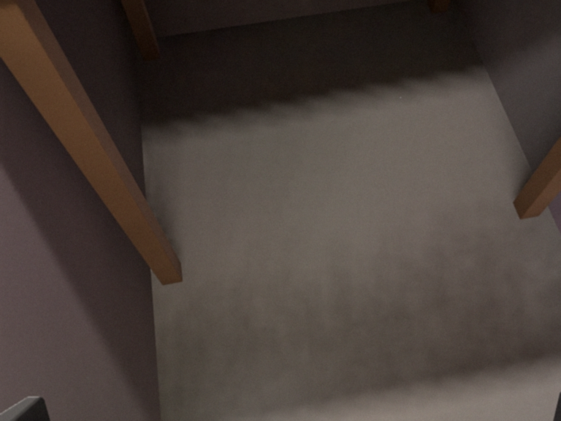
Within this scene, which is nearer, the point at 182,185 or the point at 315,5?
the point at 182,185

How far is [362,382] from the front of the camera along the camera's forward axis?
93.8cm

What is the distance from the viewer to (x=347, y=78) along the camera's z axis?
124.6 centimetres

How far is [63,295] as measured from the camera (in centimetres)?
58.9

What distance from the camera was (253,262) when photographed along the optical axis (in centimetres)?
104.9

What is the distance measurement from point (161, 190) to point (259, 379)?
43.9cm

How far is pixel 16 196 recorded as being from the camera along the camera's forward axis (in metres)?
0.51

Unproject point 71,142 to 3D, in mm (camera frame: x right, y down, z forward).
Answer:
(-235, -77, 609)

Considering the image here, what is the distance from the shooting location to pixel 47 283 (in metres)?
0.55

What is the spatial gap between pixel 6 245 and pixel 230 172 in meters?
0.69

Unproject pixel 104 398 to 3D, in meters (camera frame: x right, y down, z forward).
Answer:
(-0.215, 0.230, 0.662)

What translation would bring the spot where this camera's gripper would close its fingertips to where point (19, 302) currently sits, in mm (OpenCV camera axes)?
(-236, 42, 376)

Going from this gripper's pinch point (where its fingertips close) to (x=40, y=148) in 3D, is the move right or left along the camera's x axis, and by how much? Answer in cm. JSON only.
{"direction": "left", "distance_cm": 26.8}

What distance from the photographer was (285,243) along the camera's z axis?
1.06 meters

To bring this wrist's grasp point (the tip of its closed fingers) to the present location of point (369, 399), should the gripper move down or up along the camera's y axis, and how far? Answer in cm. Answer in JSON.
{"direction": "down", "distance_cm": 28.2}

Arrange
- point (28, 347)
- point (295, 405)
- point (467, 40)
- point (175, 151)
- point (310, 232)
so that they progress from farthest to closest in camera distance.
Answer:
point (467, 40)
point (175, 151)
point (310, 232)
point (295, 405)
point (28, 347)

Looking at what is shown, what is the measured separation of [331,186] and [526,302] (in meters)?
0.43

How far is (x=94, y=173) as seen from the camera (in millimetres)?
670

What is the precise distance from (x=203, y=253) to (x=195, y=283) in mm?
61

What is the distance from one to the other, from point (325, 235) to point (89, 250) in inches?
19.59

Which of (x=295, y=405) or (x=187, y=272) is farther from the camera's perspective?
(x=187, y=272)

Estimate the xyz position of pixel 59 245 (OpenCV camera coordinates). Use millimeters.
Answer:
(-246, 39, 601)

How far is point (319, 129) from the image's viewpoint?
1.19 meters

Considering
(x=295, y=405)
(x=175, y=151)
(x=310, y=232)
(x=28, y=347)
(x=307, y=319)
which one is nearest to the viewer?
(x=28, y=347)

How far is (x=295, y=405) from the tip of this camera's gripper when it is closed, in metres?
0.87

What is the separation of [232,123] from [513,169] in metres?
0.60
